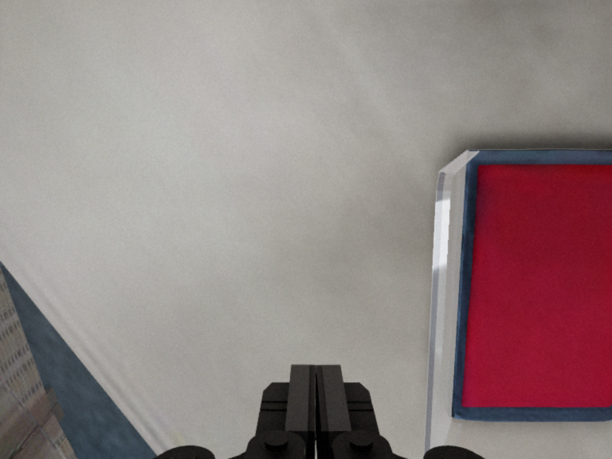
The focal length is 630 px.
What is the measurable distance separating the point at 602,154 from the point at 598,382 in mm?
105

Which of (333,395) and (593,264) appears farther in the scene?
(593,264)

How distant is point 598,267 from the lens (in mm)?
275

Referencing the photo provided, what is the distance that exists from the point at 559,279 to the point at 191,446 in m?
0.201

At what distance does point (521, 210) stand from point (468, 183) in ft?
0.085

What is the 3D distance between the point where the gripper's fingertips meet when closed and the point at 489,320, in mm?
137

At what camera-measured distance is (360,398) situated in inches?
6.29

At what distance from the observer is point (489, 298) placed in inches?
10.96

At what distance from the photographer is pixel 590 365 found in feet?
0.937

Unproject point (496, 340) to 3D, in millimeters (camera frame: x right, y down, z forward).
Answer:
(86, 50, 283)

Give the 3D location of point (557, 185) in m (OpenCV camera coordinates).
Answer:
(0.107, -0.019, 0.267)

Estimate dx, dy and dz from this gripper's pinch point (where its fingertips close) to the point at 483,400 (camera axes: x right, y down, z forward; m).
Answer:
(0.079, 0.031, 0.121)

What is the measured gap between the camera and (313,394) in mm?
154

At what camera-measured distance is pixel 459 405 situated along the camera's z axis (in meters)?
0.291

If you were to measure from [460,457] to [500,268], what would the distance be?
164mm

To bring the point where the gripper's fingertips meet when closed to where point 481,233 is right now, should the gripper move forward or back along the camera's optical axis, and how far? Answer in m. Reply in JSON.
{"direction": "forward", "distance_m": 0.103}

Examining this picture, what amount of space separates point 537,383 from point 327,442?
0.182 meters

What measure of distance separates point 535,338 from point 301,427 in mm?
178

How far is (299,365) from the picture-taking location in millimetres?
170

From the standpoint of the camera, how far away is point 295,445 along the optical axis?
0.427 feet

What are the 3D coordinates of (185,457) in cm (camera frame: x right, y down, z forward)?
(-2.4, 4.5, 12.3)

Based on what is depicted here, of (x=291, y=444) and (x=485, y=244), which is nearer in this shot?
(x=291, y=444)

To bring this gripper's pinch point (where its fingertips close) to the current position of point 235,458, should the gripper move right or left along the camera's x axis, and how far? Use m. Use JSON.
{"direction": "left", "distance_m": 0.018}

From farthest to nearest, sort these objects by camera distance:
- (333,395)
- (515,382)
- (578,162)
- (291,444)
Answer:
(515,382) → (578,162) → (333,395) → (291,444)

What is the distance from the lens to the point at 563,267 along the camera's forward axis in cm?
27.5

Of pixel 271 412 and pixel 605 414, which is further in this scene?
pixel 605 414

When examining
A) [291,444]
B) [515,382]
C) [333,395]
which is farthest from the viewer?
[515,382]
